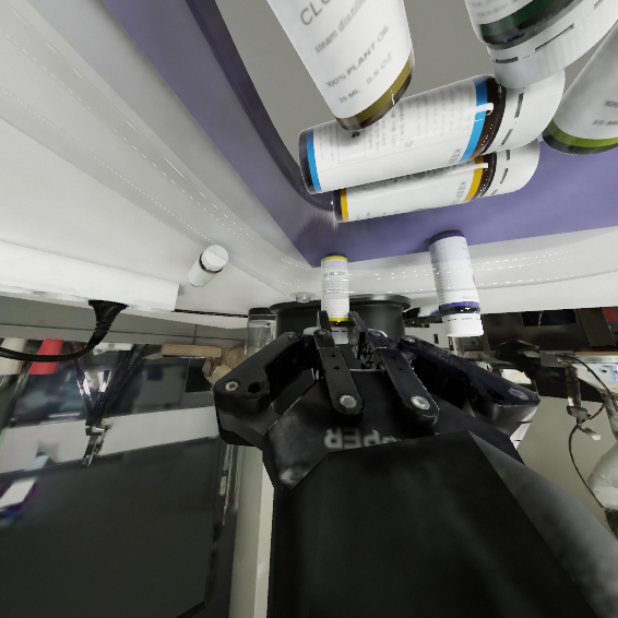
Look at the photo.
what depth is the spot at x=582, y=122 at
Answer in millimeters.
roughly 65mm
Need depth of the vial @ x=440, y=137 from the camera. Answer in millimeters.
roughly 65mm
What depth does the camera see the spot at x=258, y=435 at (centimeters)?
roughly 7.8cm
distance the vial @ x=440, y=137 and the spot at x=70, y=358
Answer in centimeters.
roughly 35.0cm
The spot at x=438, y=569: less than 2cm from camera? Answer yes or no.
no
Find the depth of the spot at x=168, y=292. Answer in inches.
roughly 10.9in
